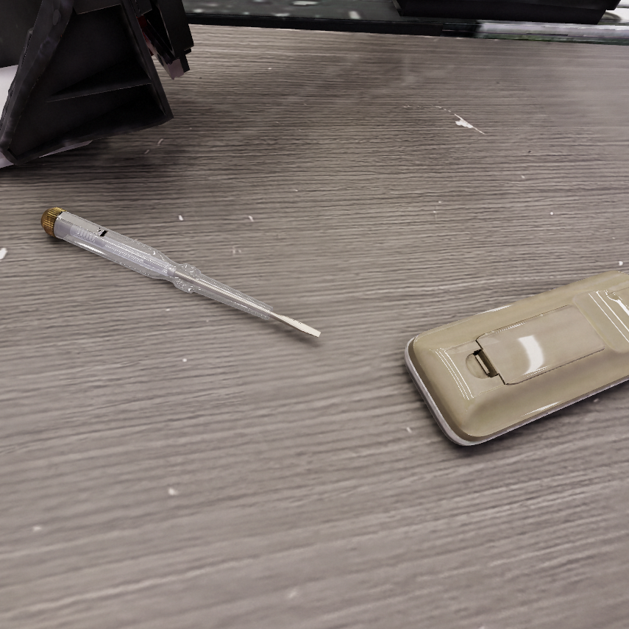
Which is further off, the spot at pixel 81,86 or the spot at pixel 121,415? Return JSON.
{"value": "spot at pixel 81,86"}
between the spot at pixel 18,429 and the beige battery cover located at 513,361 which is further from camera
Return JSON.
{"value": "beige battery cover located at 513,361"}
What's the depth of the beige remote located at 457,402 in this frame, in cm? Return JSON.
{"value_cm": 18.8}
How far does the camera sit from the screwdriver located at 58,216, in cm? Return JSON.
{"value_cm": 20.8}
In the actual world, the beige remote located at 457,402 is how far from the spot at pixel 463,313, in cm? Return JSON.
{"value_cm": 6.3}
